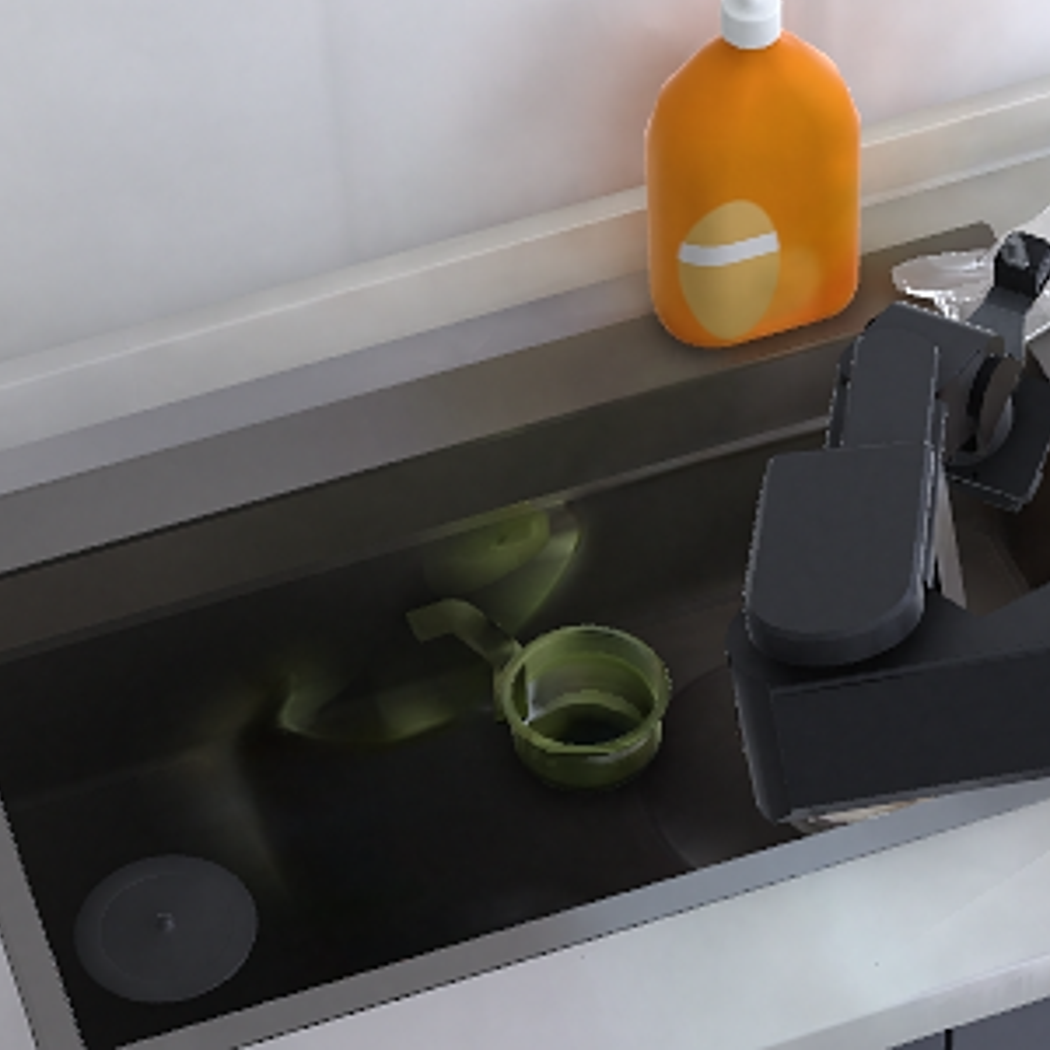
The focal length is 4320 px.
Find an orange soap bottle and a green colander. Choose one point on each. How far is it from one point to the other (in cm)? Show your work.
Orange soap bottle: pixel (712, 159), depth ~ 256.4 cm
Green colander: pixel (565, 705), depth ~ 273.7 cm
Difference in the image plane ~ 34.7 cm
Depth difference = 273.7 - 256.4 = 17.3 cm
Straight-line distance = sqrt(difference in the image plane**2 + depth difference**2) = sqrt(34.7**2 + 17.3**2) = 38.8 cm
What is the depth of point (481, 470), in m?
2.655
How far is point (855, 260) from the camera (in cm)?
267.4
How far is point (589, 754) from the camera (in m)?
2.648
